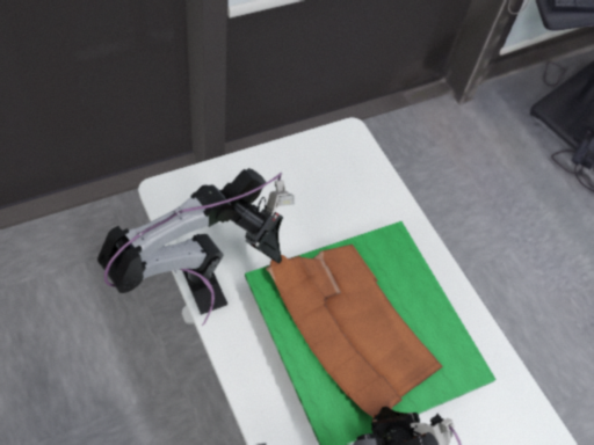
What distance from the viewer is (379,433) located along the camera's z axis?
144.0cm

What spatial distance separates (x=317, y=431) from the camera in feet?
5.08

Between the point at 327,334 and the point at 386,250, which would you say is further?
the point at 386,250

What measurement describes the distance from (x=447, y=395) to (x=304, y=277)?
1.444ft

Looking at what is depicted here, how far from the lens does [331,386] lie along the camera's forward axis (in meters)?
1.61

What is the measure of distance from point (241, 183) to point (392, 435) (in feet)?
2.09

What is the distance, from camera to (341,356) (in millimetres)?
1635

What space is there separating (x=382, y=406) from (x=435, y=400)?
0.15 meters

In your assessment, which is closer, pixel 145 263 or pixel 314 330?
pixel 145 263

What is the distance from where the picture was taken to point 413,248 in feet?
6.02

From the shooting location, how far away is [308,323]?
1672mm

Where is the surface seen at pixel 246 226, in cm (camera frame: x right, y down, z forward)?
(-12.0, 1.0, 164.4)

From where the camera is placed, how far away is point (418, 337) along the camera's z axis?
1.70m

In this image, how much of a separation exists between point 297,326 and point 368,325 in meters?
0.18

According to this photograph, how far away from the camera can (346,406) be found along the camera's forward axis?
62.46 inches

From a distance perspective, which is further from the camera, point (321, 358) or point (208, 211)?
point (321, 358)

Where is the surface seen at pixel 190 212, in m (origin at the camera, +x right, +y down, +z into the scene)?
(-0.234, -0.022, 1.525)
